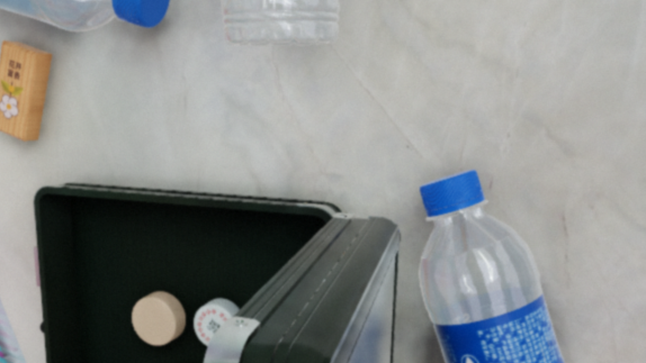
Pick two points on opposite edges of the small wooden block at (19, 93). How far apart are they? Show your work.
Physical span ≈ 6.1 cm
Edges: (12, 136), (27, 45)
Span in the image = √((27 − 12)² + (136 − 45)²) = 92 px
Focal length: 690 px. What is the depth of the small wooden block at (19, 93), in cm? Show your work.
Depth = focal length × physical span / span in the image = 690 × 6.1 / 92 = 45.8 cm
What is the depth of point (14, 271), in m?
0.511
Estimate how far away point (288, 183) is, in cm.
41.5
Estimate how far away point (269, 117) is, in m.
0.411
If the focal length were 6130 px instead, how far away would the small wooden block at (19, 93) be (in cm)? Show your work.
Depth = focal length × physical span / span in the image = 6130 × 6.1 / 92 = 406.4 cm
